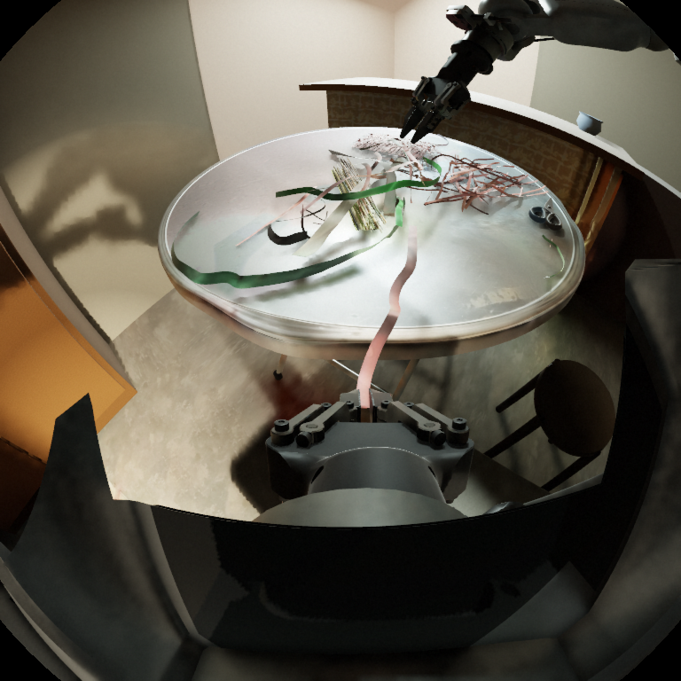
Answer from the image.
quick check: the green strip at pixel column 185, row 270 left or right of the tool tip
left
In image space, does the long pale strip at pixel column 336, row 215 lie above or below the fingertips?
The long pale strip at pixel column 336, row 215 appears above the fingertips in the picture.
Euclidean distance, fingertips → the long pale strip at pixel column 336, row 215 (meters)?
Something like 0.336 meters.
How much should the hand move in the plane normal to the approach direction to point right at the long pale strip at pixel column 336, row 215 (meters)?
The gripper should go 0.037 meters left and 0.213 meters up.
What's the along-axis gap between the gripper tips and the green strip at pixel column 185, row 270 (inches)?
The green strip at pixel column 185, row 270 is 7.5 inches ahead.
